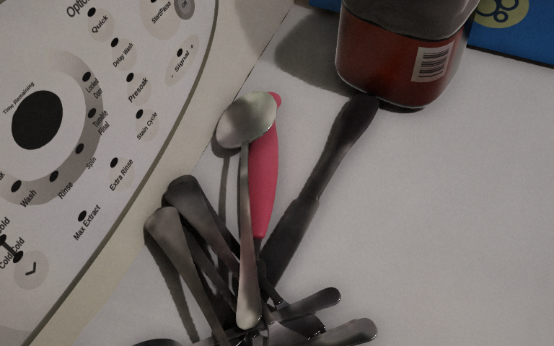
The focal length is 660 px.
Input: depth check: point [549, 138] vs the metal utensil near [203, 223], which is farther
Answer in a sentence.
Output: From the camera's viewpoint, the farther of point [549, 138] and the metal utensil near [203, 223] is point [549, 138].
Input: Roughly how far is the spoon near [248, 123] from point [254, 122] in the actual scene? (in meters) Answer in a sentence.
Output: distance from the spoon near [248, 123] to point [254, 122] is roughly 0.006 m
Input: At what distance from the camera does the spoon near [248, 123] appear? (in meters) Answer in a sentence.
Output: Looking through the camera, the spoon near [248, 123] is about 0.452 m away.
Input: Camera-to-point [64, 119] range? (in meters) Answer in a sentence.
Output: The camera's distance to point [64, 119] comes out to 0.356 m.
Input: Would you say point [507, 165] or point [85, 29] is farther from the camera? Answer in a sentence.
Output: Comparing how far point [507, 165] and point [85, 29] are from the camera, the farther is point [507, 165].
Input: Compute the depth of point [254, 122] in camera coordinates. (in meters) Answer in a sentence.
Output: Point [254, 122] sits 0.449 m from the camera.
Input: camera to point [485, 298] distance pls
(in meters) Answer in a sentence.
Output: Measured from the camera, point [485, 298] is 0.384 m away.
